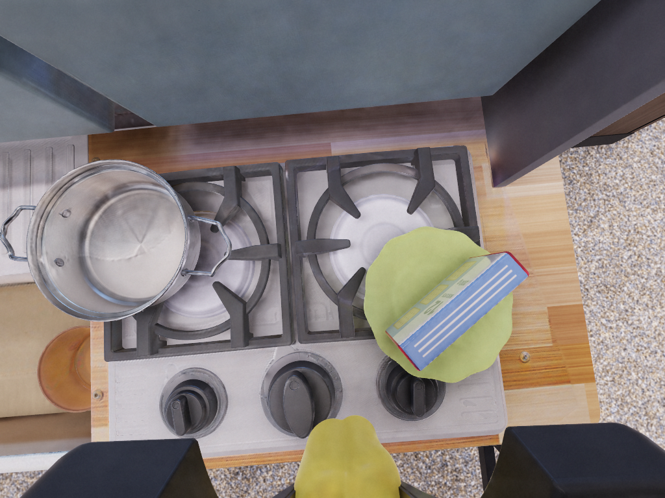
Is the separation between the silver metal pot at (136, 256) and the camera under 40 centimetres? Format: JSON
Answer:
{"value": true}
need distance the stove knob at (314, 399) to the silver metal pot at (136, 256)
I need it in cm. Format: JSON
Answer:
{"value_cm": 15.8}
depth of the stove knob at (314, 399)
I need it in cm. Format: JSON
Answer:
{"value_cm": 20.1}
